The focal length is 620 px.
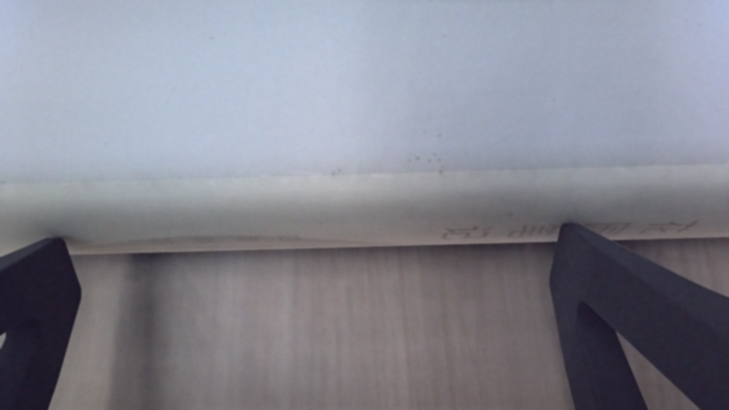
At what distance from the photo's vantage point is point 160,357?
131 millimetres

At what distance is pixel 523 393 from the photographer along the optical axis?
0.422 feet

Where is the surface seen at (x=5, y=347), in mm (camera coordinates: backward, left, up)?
(-102, 60, -24)

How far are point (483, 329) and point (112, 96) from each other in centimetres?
8.6

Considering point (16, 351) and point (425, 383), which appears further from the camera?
point (425, 383)

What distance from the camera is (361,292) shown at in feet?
0.438

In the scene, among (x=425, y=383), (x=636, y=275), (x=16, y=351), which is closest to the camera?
(x=636, y=275)

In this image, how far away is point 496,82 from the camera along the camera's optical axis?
10.1 cm

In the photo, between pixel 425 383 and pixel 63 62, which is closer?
pixel 63 62

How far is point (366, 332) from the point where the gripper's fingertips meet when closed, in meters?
0.027

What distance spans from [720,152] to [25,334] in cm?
11.8

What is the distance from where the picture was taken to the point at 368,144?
9.9 centimetres

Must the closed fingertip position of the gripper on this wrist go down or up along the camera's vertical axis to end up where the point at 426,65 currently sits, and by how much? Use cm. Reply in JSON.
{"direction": "up", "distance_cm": 3.3}

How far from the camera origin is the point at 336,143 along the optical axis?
9.9 centimetres

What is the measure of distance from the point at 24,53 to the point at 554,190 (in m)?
0.091

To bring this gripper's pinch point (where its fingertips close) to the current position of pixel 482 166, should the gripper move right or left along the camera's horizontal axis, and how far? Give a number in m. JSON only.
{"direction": "right", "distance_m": 0.029}

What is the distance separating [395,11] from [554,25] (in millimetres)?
27

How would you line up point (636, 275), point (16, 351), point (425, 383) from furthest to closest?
point (425, 383) > point (16, 351) > point (636, 275)

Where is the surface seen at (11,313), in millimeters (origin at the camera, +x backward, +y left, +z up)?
(-95, 54, -17)

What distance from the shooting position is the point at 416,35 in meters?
0.103

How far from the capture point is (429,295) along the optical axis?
13.3 centimetres

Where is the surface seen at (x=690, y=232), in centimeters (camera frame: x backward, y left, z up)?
(-11.9, -6.3, -0.5)

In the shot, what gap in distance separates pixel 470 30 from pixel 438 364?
0.069 meters

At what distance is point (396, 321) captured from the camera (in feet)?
0.434

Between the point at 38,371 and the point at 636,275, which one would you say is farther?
the point at 38,371

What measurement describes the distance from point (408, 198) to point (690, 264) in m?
0.073

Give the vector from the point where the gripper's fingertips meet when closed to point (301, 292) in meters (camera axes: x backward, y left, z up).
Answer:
(-0.019, 0.004, -0.009)
